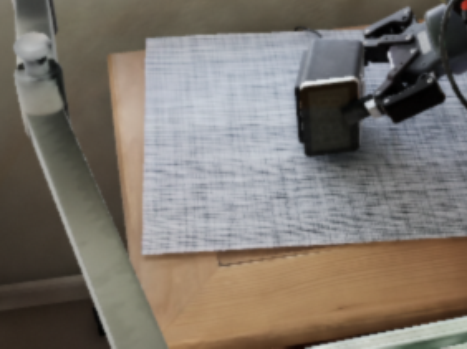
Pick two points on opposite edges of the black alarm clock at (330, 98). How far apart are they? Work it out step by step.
Physical span ≈ 12.1 cm
Opposite edges: (330, 40), (330, 153)
Span in the image = 153 - 40 = 113 px
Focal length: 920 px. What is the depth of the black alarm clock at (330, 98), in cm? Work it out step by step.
Distance = focal length · physical span / span in the image = 920 · 12.1 / 113 = 98.5 cm
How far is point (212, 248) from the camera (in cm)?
91.1
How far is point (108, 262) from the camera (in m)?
0.397
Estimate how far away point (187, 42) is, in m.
1.135
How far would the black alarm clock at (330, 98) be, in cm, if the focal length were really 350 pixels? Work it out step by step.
Distance = focal length · physical span / span in the image = 350 · 12.1 / 113 = 37.5 cm
